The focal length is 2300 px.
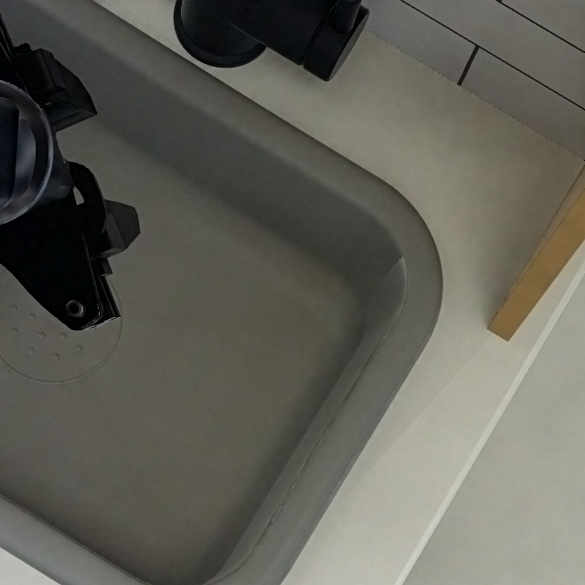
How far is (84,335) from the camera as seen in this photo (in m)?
0.853

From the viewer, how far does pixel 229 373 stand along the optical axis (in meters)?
0.855

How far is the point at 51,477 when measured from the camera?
836mm

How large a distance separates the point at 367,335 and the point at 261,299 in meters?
0.048

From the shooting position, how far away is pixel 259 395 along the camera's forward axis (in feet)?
2.800

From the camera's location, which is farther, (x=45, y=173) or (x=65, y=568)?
(x=65, y=568)

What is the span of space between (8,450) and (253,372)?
0.095 metres

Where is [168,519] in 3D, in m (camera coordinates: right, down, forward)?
(-0.045, 0.083, 0.836)

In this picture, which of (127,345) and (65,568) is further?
(127,345)

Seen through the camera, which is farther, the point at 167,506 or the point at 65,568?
the point at 167,506

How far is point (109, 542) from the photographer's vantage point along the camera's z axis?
82.9 cm

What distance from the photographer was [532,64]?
2.588 ft

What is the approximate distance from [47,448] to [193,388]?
0.058 meters

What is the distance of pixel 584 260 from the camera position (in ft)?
2.688

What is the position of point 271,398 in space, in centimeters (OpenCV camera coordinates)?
(-0.8, 3.9, 85.4)

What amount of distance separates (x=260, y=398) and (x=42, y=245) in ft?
0.698

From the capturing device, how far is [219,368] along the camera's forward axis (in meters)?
0.855

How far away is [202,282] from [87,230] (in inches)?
8.00

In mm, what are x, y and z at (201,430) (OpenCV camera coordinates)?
(-34, 51, 847)

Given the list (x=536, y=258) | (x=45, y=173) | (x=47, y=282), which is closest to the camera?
(x=45, y=173)

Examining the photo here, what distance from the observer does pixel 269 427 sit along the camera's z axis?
0.850 meters

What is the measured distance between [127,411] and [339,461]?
101 millimetres

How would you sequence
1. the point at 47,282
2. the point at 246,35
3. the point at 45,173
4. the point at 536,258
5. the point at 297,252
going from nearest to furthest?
1. the point at 45,173
2. the point at 47,282
3. the point at 536,258
4. the point at 246,35
5. the point at 297,252
